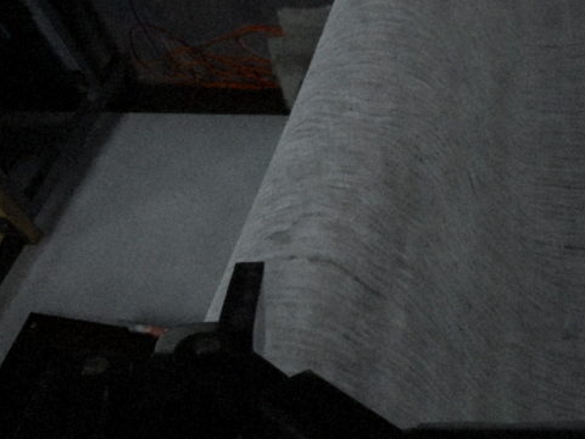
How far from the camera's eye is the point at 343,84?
0.767ft

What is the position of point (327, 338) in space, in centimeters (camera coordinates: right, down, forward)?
(1.0, 3.2, 17.5)

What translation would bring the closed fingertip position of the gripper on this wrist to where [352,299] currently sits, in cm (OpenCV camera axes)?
(-1.9, 0.7, 1.0)

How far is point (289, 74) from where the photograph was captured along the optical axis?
6.644 feet

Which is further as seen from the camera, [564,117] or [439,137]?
[564,117]

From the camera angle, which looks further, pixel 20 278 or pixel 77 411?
pixel 20 278

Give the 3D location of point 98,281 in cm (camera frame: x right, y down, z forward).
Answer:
(-55.7, 17.6, 185.5)

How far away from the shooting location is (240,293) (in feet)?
0.46

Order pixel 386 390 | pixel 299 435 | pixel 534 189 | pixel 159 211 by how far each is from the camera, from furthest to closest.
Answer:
pixel 159 211 > pixel 534 189 > pixel 386 390 > pixel 299 435

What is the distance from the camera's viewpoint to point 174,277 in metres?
1.79

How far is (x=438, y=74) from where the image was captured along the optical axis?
0.24 meters

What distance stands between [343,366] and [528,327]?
0.360 feet

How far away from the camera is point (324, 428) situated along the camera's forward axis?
8.6 centimetres

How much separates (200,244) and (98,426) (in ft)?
5.79

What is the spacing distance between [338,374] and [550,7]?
10.99 inches

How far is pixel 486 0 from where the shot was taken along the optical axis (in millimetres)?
306

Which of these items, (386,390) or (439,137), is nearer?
(386,390)

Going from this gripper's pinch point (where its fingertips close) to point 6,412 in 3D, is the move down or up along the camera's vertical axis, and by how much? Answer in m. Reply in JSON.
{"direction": "down", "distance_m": 0.466}

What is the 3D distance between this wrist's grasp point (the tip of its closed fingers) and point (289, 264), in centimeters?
4.1

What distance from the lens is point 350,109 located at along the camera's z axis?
0.22 metres

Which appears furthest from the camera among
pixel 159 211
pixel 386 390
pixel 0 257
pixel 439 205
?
pixel 159 211

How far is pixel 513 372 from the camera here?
0.23 m

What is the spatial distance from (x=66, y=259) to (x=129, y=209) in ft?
0.78

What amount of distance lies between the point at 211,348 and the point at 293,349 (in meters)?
0.06

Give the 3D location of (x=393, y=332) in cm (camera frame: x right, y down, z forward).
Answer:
(2.9, 3.2, 18.2)

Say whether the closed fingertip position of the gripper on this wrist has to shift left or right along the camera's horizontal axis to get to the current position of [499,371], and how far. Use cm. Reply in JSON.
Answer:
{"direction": "right", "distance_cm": 3.9}

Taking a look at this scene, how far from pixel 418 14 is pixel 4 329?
1.82 meters
